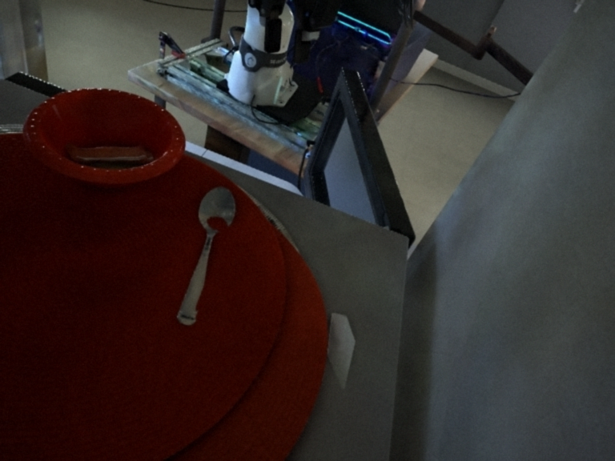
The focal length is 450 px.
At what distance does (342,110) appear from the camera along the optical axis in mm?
909

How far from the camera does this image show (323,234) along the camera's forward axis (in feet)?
1.75

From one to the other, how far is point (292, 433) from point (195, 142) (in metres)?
2.10

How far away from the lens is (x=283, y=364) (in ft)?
1.25

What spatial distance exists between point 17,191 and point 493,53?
97.4 centimetres

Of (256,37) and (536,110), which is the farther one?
(256,37)

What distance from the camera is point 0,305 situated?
0.35 meters

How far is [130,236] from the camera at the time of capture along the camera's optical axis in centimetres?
43.1

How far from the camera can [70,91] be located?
47.8cm

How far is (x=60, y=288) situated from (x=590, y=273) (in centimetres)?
38.6

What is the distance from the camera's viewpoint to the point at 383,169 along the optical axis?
0.68 m

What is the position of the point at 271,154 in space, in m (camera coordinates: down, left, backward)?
(-0.190, 0.092, -1.138)

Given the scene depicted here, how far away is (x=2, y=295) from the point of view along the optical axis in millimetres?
354

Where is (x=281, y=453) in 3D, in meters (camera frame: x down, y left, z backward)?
(0.163, 0.019, -0.331)

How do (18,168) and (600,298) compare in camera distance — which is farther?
(18,168)

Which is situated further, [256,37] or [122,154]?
[256,37]

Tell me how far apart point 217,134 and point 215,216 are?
776 millimetres
